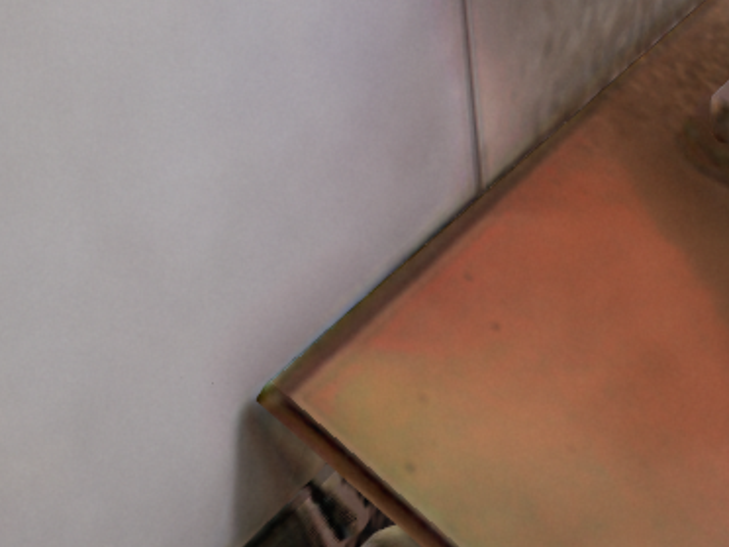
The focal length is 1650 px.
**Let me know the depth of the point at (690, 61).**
58.4 centimeters

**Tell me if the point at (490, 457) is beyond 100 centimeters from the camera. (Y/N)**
N

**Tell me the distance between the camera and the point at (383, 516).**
47.7 centimeters

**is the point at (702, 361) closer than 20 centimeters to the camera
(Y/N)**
N

